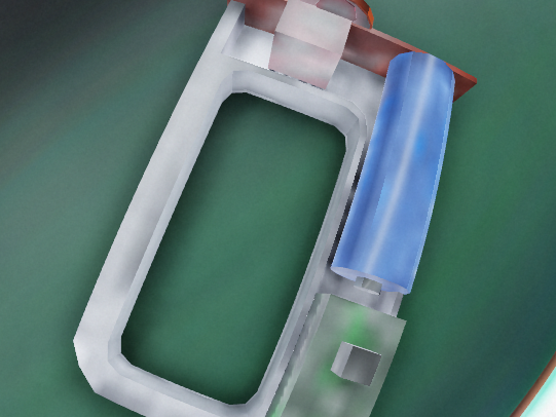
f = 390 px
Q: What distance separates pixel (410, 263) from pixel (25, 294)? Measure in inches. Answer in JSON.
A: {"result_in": 3.4}
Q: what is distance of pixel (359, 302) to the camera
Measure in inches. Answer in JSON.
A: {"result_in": 3.4}
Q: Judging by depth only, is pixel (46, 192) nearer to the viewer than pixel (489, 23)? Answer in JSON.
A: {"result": true}
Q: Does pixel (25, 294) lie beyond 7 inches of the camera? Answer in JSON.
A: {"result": false}
